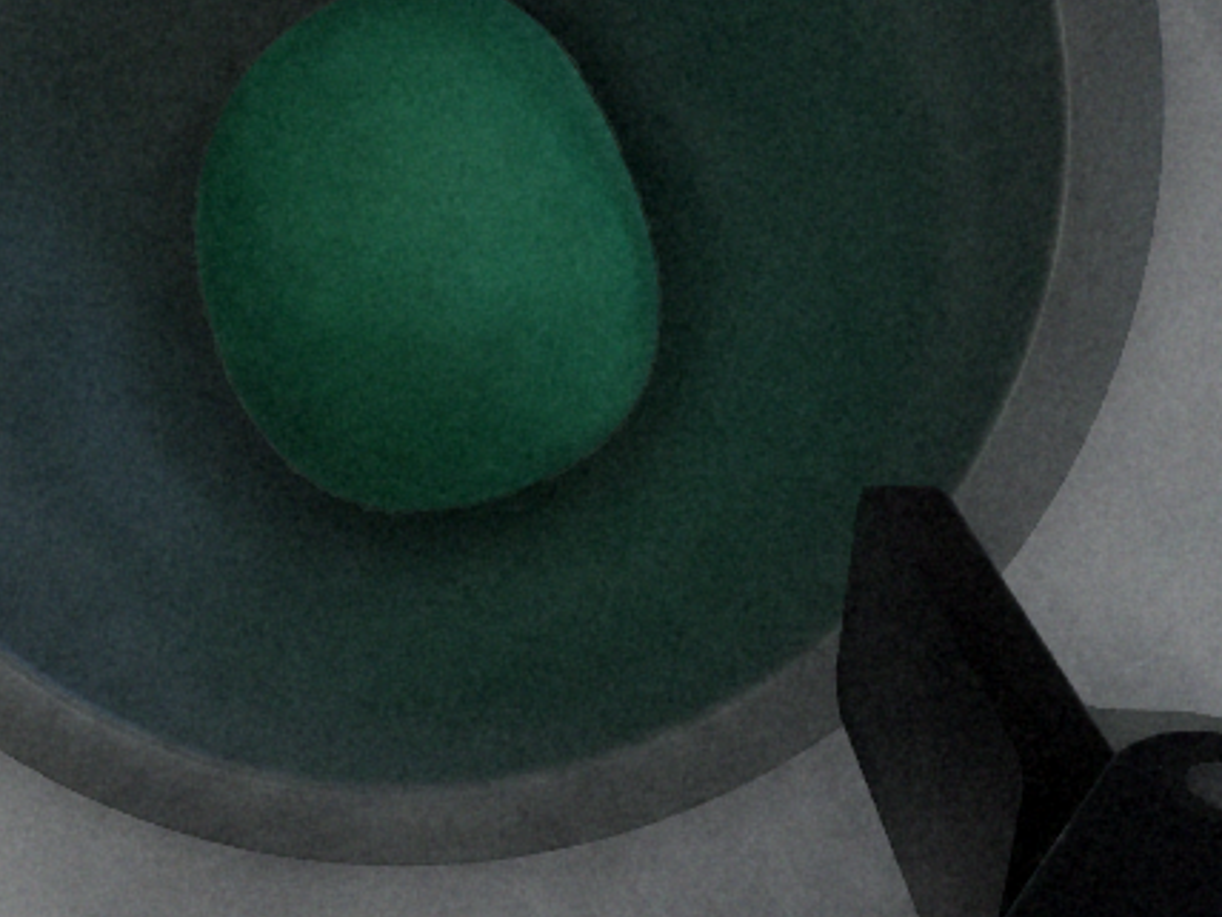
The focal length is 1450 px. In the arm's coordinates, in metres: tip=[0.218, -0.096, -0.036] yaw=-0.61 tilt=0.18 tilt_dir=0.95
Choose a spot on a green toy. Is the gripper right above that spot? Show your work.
Green toy: pixel (404, 198)
Spot straight below the gripper: (369, 412)
Gap right in the image: about 0.004 m
Gap up in the image: about 0.025 m
Image right, in the arm's axes = (cos(yaw), sin(yaw)) = (cos(-0.61), sin(-0.61)) = (0.820, -0.573)
Image up, in the arm's axes = (-sin(yaw), cos(yaw)) = (0.573, 0.820)
Move = gap right * image right + gap up * image up = 0.004 * (0.820, -0.573) + 0.025 * (0.573, 0.820) = (0.018, 0.018) m
Goal = tip + move = (0.218, -0.096) + (0.018, 0.018) = (0.236, -0.078) m
Length of the move = sqrt(0.018^2 + 0.018^2) = 0.025 m
Lined up (within 0.02 m)? 0.025 >= 0.02, so no
